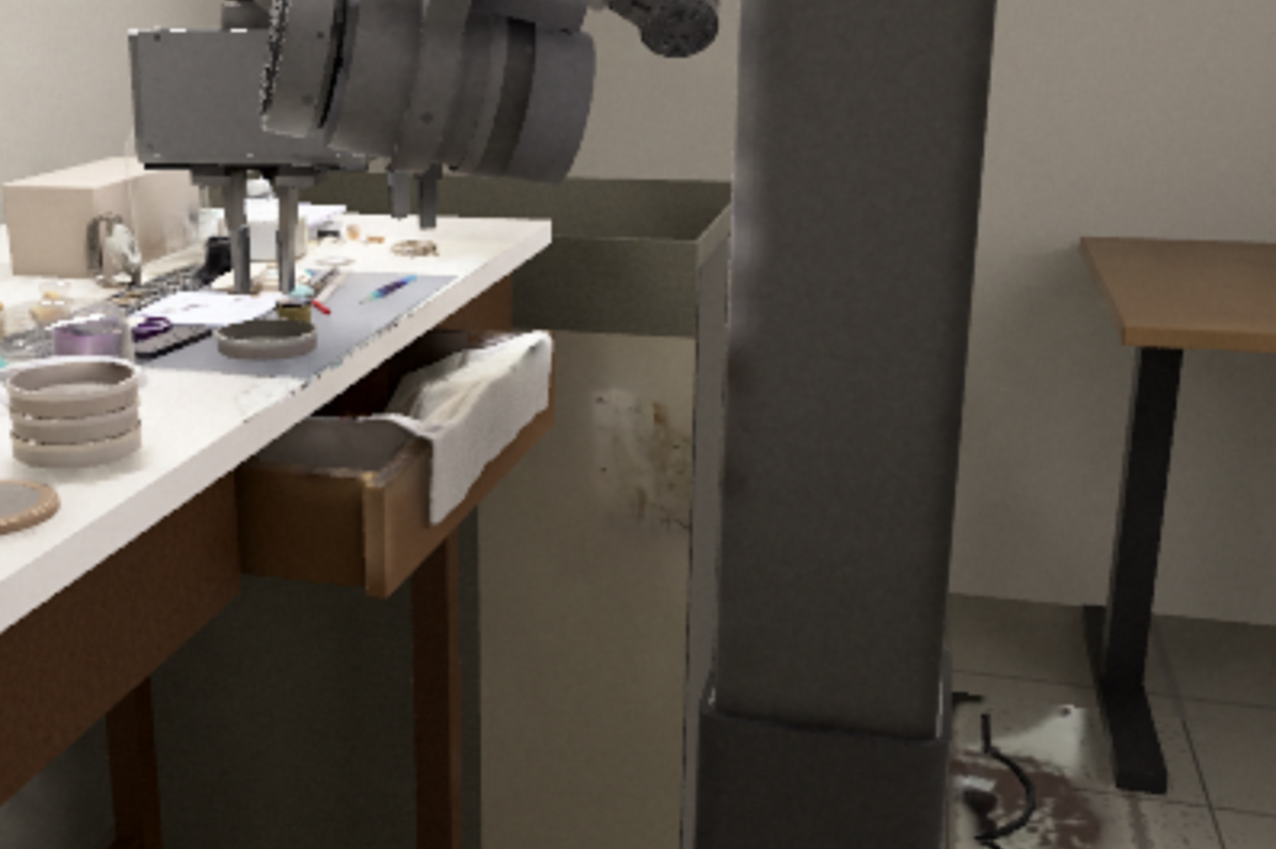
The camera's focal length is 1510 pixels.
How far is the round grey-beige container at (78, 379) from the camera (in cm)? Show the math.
Real span ≈ 6.6 cm
Edge pixels: (6, 389), (137, 389)
Apparent span = 137 − 6 = 131 px
Distance from the camera = focal length × real span ÷ apparent span = 1510 × 6.6 ÷ 131 = 76.1 cm
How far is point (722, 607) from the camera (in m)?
0.981
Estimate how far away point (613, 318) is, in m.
1.557
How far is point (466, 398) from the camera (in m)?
1.030
